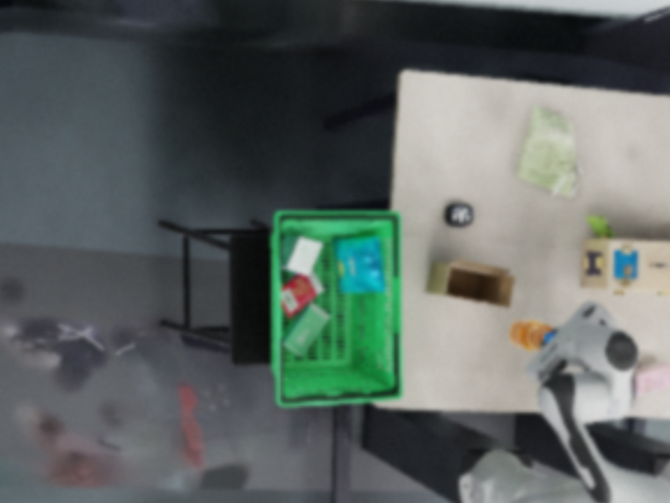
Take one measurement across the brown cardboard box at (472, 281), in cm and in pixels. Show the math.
Real span ≈ 19.4 cm
Edges: (428, 273), (511, 289)
Span in pixels = √((511 − 428)² + (289 − 273)²) = 85 px
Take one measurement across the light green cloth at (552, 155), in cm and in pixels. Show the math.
Real span ≈ 16.8 cm
Edges: (545, 187), (562, 118)
Span in pixels = √((562 − 545)² + (187 − 118)²) = 71 px
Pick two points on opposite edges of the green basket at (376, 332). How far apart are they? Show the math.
Real span ≈ 40.1 cm
Edges: (337, 211), (337, 402)
Span in pixels = 402 − 211 = 191 px
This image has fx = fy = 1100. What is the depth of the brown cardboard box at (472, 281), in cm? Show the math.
Distance = focal length × real span ÷ span in pixels = 1100 × 19.4 ÷ 85 = 251.1 cm
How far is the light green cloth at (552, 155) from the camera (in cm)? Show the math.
Distance = focal length × real span ÷ span in pixels = 1100 × 16.8 ÷ 71 = 260.3 cm
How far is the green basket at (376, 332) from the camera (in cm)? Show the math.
Distance = focal length × real span ÷ span in pixels = 1100 × 40.1 ÷ 191 = 230.9 cm
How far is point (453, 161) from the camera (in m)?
2.549
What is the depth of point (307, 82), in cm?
321.9
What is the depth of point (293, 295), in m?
2.458
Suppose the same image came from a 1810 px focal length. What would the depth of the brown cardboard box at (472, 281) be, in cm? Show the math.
Distance = focal length × real span ÷ span in pixels = 1810 × 19.4 ÷ 85 = 413.1 cm
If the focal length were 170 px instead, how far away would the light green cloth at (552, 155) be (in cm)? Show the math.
Distance = focal length × real span ÷ span in pixels = 170 × 16.8 ÷ 71 = 40.2 cm
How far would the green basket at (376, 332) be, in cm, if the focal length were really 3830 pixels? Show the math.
Distance = focal length × real span ÷ span in pixels = 3830 × 40.1 ÷ 191 = 804.1 cm
